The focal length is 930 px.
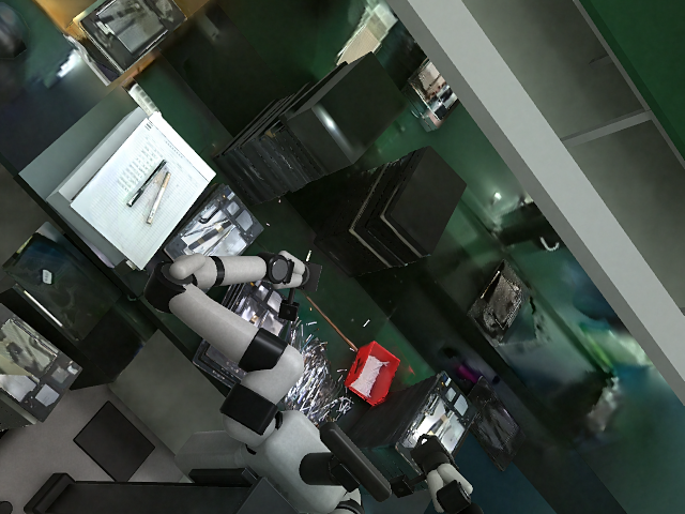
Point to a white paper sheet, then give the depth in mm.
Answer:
[150, 140], 2131 mm

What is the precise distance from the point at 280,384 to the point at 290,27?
1.238 m

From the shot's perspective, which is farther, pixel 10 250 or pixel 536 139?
pixel 10 250

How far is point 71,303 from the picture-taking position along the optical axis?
213.1 centimetres

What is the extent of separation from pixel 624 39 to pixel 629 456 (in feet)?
5.171

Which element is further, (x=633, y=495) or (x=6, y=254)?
(x=633, y=495)

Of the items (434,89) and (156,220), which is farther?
(434,89)

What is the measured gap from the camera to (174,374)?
3010 mm

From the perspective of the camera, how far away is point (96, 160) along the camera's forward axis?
2.091m

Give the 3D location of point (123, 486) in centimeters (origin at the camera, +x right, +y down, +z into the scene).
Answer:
(-51.0, 53.5, 217.4)

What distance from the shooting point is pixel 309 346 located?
8.012 feet

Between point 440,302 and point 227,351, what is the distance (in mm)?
1132

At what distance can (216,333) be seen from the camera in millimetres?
1737

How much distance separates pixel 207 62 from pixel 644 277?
1.297 m

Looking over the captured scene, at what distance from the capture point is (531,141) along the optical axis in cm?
150.9

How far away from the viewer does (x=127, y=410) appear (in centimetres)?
268.7

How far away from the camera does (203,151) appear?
235.8 cm

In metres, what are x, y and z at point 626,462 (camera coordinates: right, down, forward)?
(0.953, 0.687, 3.130)
